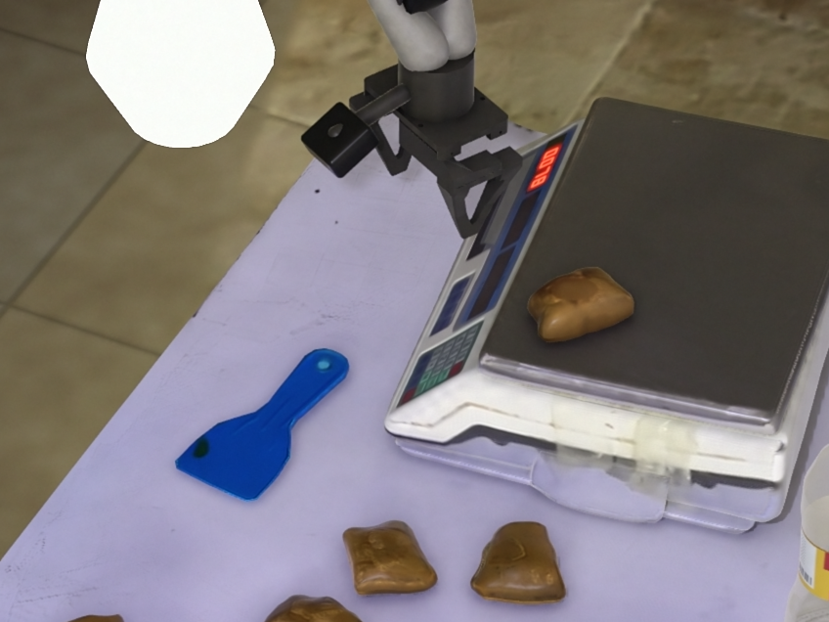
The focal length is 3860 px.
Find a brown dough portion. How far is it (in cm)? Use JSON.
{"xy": [573, 315], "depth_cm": 290.0}
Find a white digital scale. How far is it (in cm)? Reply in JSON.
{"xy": [632, 200], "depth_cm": 303.8}
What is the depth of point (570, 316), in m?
2.90
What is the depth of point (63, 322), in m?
4.48
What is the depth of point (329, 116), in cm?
283.3
